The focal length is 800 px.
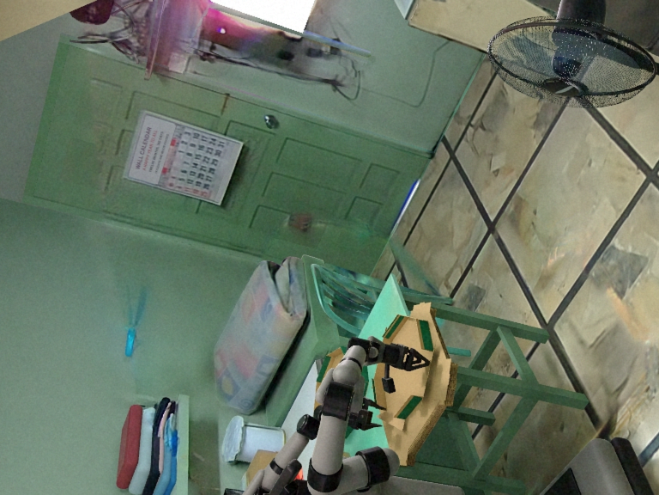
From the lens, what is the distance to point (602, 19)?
222.8 cm

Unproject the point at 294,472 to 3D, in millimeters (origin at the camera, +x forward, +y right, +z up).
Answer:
(2119, -92, -593)

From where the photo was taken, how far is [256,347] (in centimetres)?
354.2

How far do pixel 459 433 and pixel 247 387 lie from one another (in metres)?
1.023

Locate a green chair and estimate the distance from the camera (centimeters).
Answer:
(351, 327), 352.5 centimeters

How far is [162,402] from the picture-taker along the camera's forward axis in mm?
3378

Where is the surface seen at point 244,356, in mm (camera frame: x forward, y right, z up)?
(3583, -381, -485)

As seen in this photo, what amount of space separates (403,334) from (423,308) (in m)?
0.137

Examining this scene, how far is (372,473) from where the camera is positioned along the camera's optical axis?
2.092 meters

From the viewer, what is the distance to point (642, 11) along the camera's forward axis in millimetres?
2676

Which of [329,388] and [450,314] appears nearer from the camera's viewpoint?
[329,388]

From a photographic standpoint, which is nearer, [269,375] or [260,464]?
[260,464]

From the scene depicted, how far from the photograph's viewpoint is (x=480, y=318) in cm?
304.0

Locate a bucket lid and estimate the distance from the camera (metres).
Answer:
(232, 449), 3.414 metres

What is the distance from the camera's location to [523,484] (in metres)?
3.057

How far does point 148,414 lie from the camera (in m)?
3.327

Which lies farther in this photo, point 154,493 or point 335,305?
point 335,305

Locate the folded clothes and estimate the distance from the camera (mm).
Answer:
[157,468], 3094 mm

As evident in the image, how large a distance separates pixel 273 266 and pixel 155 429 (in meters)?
0.910

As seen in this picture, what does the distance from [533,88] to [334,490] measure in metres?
1.246
